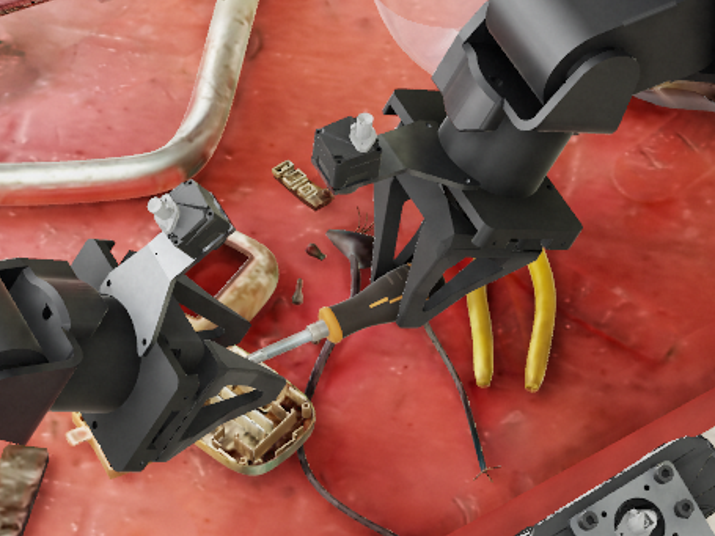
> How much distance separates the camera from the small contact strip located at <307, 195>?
Roughly 2.04 m.
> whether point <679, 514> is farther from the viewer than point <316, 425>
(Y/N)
N.
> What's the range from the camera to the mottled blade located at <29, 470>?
Roughly 1.91 m.
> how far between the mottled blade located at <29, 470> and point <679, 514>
Roughly 0.59 m.
